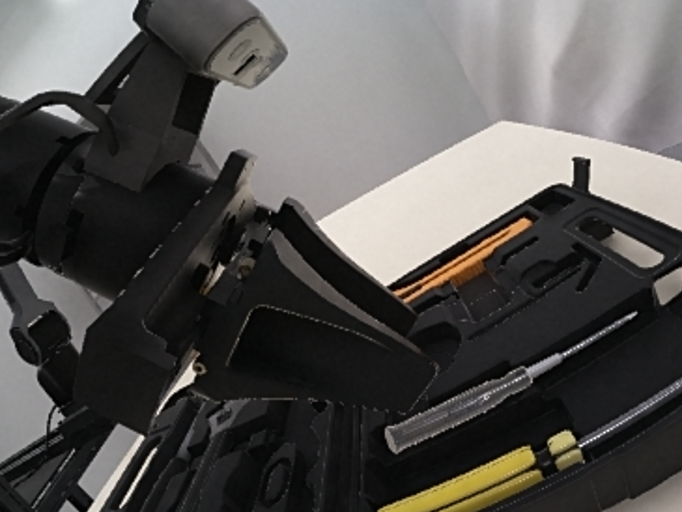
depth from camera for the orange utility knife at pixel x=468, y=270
approximately 34.0 centimeters
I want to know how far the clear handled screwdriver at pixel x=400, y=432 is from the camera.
approximately 20.5 centimeters
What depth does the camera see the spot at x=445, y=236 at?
approximately 50.5 centimeters
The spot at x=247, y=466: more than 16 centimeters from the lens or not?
yes
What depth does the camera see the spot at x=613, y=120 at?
approximately 80.0 centimeters
